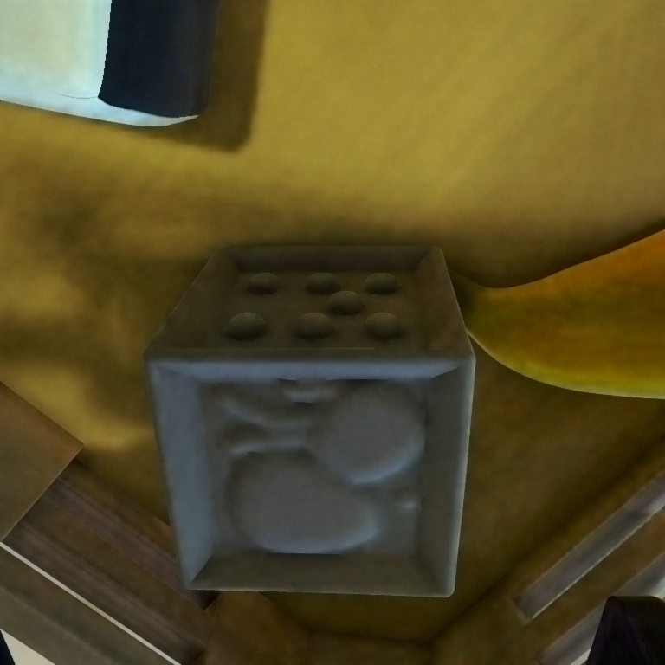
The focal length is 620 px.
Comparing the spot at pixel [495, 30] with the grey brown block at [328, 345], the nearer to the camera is the grey brown block at [328, 345].
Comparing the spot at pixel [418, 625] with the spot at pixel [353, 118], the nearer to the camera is the spot at pixel [353, 118].
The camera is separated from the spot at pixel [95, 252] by 6.2 inches.
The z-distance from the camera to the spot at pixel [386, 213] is 6.0 inches.
